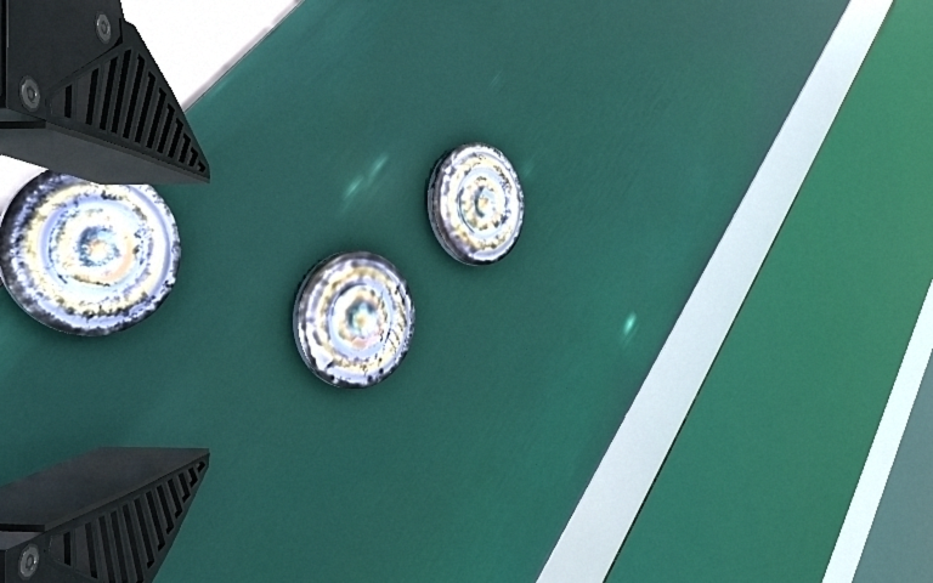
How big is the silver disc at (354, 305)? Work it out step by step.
True size ≈ 4.7 cm
Endpoints: (354, 250), (354, 388)
Size in the image = 388 - 250 = 138 px
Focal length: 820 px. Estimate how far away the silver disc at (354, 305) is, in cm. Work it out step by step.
Distance from the camera = focal length × true size / size in the image = 820 × 4.7 / 138 = 27.9 cm
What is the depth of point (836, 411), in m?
0.522
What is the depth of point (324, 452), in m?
0.277
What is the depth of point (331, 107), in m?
0.278
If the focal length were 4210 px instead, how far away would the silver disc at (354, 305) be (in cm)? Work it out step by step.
Distance from the camera = focal length × true size / size in the image = 4210 × 4.7 / 138 = 143.4 cm
